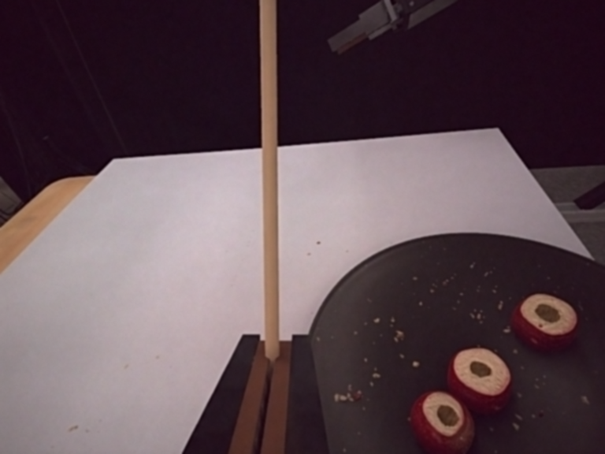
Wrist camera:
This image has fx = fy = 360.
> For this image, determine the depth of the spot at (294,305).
Close to 0.263 m.
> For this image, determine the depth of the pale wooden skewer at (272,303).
Close to 0.067 m.
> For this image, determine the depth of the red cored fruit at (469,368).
Close to 0.183 m.
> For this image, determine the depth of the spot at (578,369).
Close to 0.192 m.
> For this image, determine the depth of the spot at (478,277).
Close to 0.243 m.
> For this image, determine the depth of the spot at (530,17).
Close to 1.068 m.
